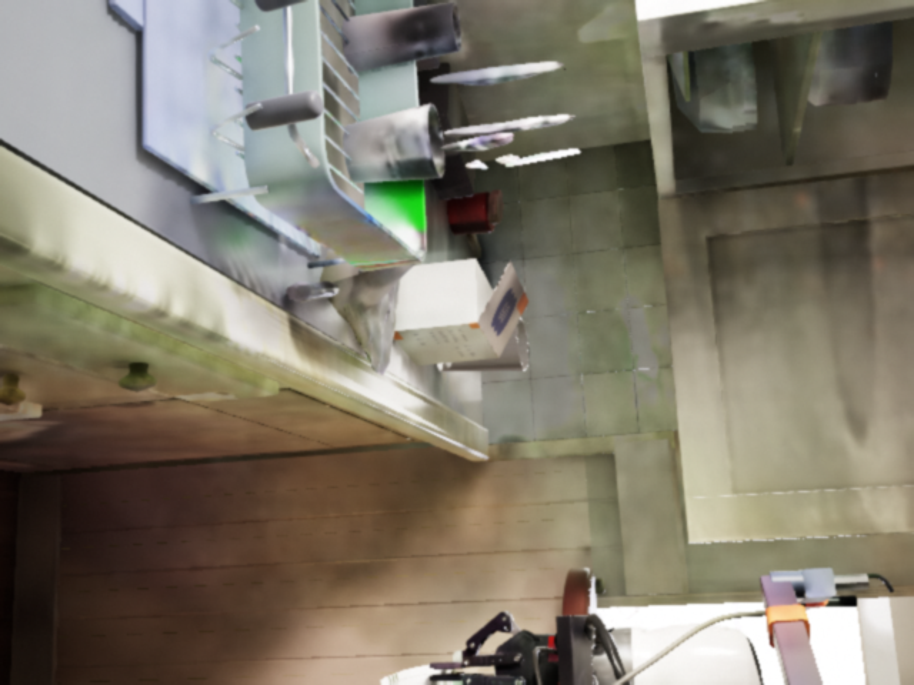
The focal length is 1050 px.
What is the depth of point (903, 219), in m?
1.219
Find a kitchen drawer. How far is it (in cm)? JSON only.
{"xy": [59, 337], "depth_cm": 88.8}
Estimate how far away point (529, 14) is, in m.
1.414
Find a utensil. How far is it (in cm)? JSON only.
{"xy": [300, 290], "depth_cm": 95.6}
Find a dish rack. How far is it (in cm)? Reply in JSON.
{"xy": [380, 231], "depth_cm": 89.8}
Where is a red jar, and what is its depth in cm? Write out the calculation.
Position in the image: (470, 216)
Edge pixels: (448, 217), (502, 210)
Apparent span = √((502 - 448)² + (217 - 210)²) = 54 px
Actual span ≈ 8.8 cm
Depth = focal length × actual span / apparent span = 1050 × 8.8 / 54 = 171.1 cm
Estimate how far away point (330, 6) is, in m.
1.177
